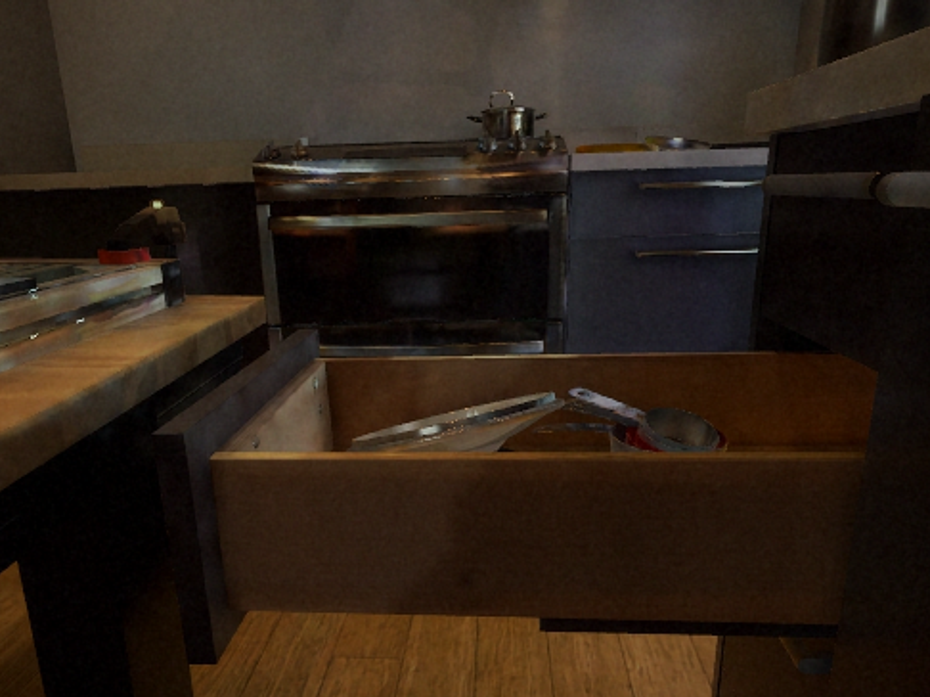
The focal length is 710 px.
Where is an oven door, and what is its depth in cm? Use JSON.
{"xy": [427, 267], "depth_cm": 172.5}
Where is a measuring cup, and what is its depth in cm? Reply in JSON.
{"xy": [678, 427], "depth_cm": 58.3}
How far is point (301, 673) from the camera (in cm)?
131.4
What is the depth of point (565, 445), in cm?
67.4
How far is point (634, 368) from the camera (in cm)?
64.5
